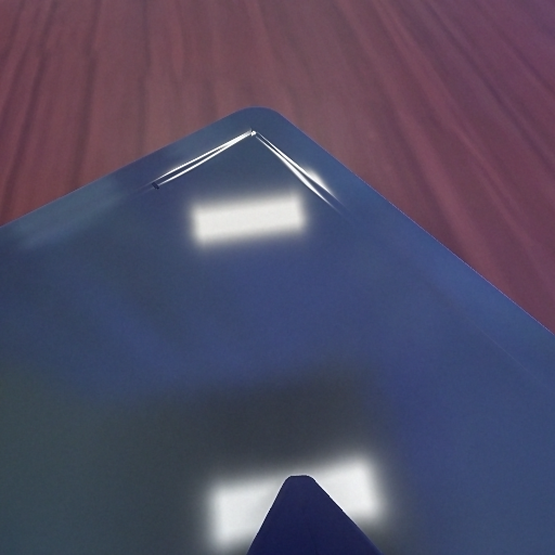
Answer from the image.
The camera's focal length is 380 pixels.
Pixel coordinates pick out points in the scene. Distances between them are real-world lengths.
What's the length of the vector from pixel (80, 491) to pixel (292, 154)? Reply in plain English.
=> A string stretched from pixel (80, 491) to pixel (292, 154) would measure 0.10 metres.
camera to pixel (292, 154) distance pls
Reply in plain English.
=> The image puts pixel (292, 154) at a depth of 0.12 metres.
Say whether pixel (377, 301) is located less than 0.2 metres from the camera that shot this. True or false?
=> True
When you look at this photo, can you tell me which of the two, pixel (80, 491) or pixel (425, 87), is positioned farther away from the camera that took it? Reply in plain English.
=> Given pixel (80, 491) and pixel (425, 87), the farther one from the lens is pixel (425, 87).
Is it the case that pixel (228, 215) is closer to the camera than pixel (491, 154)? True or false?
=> True
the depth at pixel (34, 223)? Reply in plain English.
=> The distance from the camera to pixel (34, 223) is 0.11 metres.
